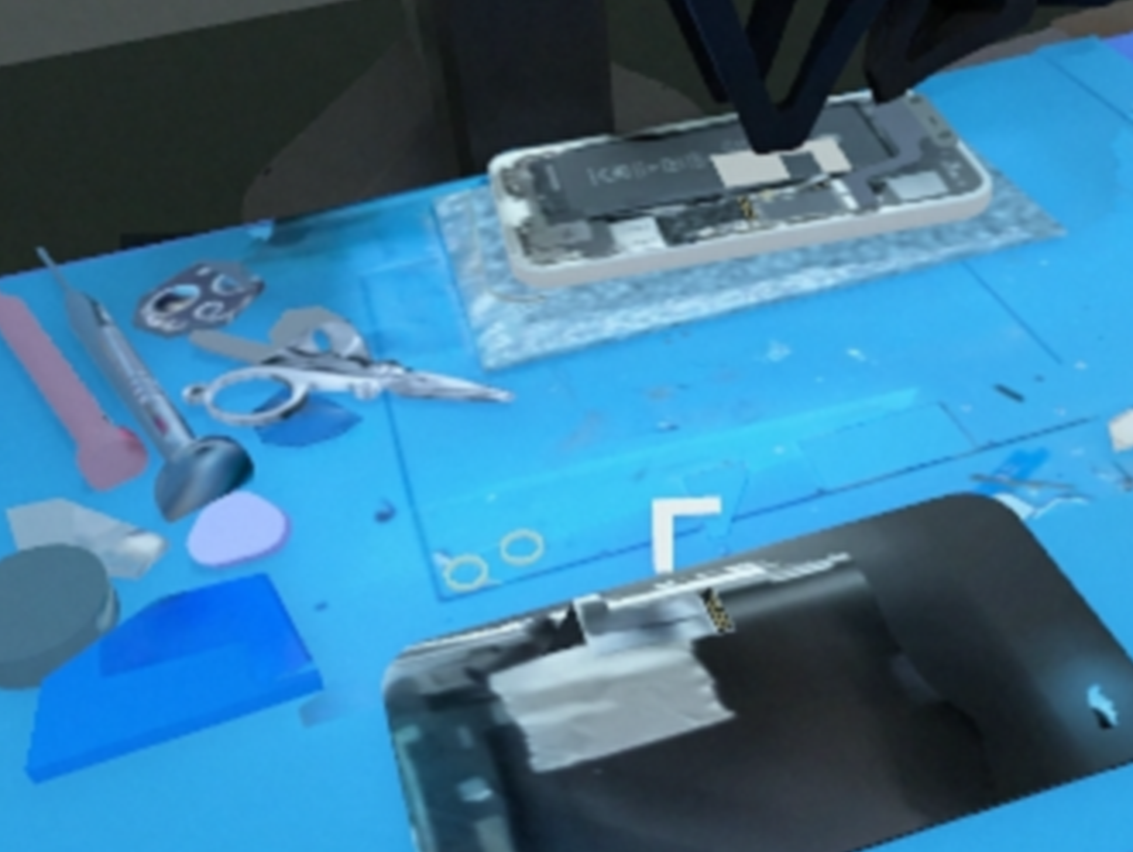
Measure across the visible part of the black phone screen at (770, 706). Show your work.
Real span: about 14.5 cm
Edges: (409, 820), (1091, 607)
Span in pixels = sqrt((1091 - 409)^2 + (820 - 607)^2) = 714 px
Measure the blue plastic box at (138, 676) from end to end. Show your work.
Real span: about 5.5 cm
Edges: (34, 712), (294, 625)
Span in pixels = sqrt((294 - 34)^2 + (712 - 625)^2) = 274 px
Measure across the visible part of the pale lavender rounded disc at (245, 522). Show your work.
Real span: about 2.2 cm
Edges: (185, 543), (279, 512)
Span in pixels = sqrt((279 - 185)^2 + (543 - 512)^2) = 99 px
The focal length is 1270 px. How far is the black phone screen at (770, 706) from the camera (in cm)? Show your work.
Distance from the camera = focal length * real span / span in pixels = 1270 * 14.5 / 714 = 25.8 cm
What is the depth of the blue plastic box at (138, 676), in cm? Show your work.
Distance from the camera = focal length * real span / span in pixels = 1270 * 5.5 / 274 = 25.5 cm
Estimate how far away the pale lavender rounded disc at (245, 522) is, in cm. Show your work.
Distance from the camera = focal length * real span / span in pixels = 1270 * 2.2 / 99 = 28.2 cm
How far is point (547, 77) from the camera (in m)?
0.910
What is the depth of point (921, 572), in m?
0.273
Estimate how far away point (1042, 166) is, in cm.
39.6
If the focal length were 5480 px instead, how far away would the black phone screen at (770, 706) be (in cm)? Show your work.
Distance from the camera = focal length * real span / span in pixels = 5480 * 14.5 / 714 = 111.3 cm
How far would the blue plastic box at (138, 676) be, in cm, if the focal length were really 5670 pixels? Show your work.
Distance from the camera = focal length * real span / span in pixels = 5670 * 5.5 / 274 = 113.8 cm
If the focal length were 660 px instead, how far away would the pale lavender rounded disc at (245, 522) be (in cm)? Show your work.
Distance from the camera = focal length * real span / span in pixels = 660 * 2.2 / 99 = 14.7 cm
